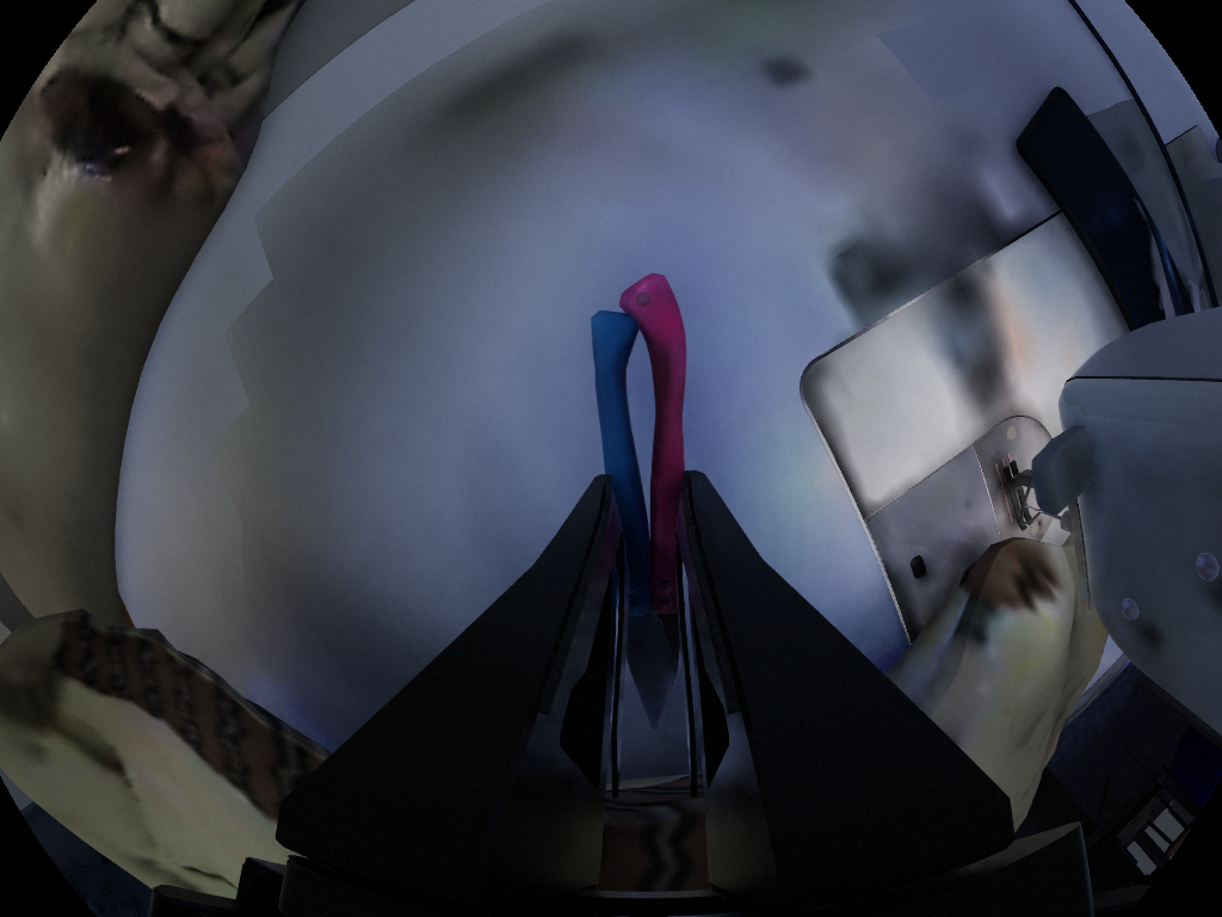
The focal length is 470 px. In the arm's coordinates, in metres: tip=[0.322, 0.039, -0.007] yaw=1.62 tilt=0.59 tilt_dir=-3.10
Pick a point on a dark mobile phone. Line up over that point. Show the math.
Dark mobile phone: pixel (1060, 177)
Going straight down, the gripper lands at: (648, 460)
Error right in the picture ≈ 0.197 m
Error up in the picture ≈ 0.116 m
Picture right, in the arm's axes = (cos(yaw), sin(yaw)) = (cos(1.62), sin(1.62)) = (-0.049, 0.999)
Picture up, in the arm's axes = (-sin(yaw), cos(yaw)) = (-0.999, -0.049)
Move = error right * picture right + error up * picture up = 0.197 * (-0.049, 0.999) + 0.116 * (-0.999, -0.049) = (-0.126, 0.191) m
Target = tip + move = (0.322, 0.039) + (-0.126, 0.191) = (0.196, 0.230) m
Length of the move = sqrt((-0.126)^2 + 0.191^2) = 0.229 m
Lined up to begin with (within 0.02 m)? 0.229 >= 0.02, so no
